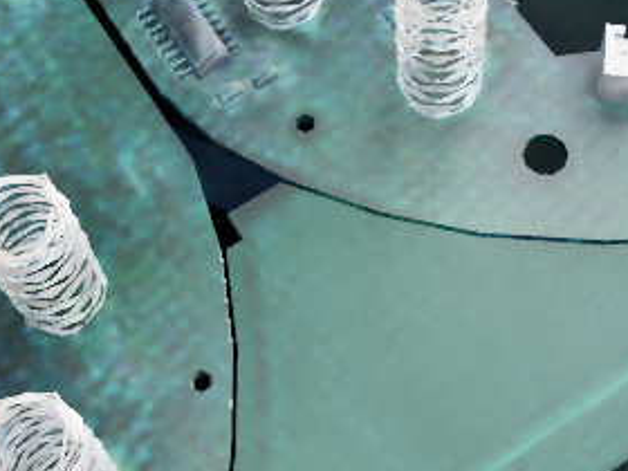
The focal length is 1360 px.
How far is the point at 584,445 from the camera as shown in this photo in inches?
4.90

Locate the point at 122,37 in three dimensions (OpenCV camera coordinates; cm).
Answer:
(-2.1, -2.1, 14.6)

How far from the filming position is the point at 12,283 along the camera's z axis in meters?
0.119

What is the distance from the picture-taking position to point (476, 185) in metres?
0.135

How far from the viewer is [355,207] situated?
0.136 meters

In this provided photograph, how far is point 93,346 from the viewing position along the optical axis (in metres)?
0.130

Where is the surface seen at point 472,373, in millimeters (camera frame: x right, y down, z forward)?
(15, 13, 127)

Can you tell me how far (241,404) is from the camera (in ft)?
0.419

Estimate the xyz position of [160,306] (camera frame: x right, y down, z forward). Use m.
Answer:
(-0.015, 0.007, 0.131)

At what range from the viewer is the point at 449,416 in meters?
0.126

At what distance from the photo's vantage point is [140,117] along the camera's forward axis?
0.139 meters

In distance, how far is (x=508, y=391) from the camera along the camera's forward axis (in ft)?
0.416
